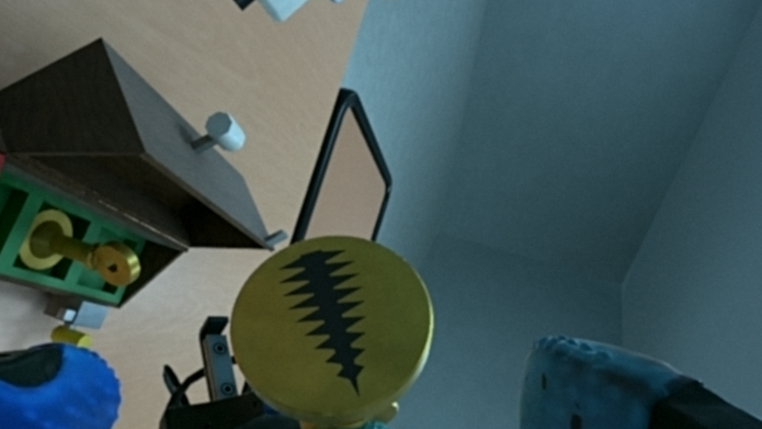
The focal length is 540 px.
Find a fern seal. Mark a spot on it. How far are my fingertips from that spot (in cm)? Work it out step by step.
Where the fingertips would meet: at (319, 371), depth: about 8.8 cm
Fern seal: at (308, 354), depth: about 10.1 cm
Ahead = object depth - fingertip depth = 10.1 - 8.8 = 1.3 cm
Right of the fingertips: about -0.4 cm
Down from the fingertips: about -0.1 cm
Straight-line distance = sqrt(ahead^2 + right^2 + down^2) = sqrt(1.3^2 + (-0.4)^2 + (-0.1)^2) = 1.4 cm
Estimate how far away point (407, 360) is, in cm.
10.0
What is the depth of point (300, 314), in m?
0.106
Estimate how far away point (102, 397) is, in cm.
8.2
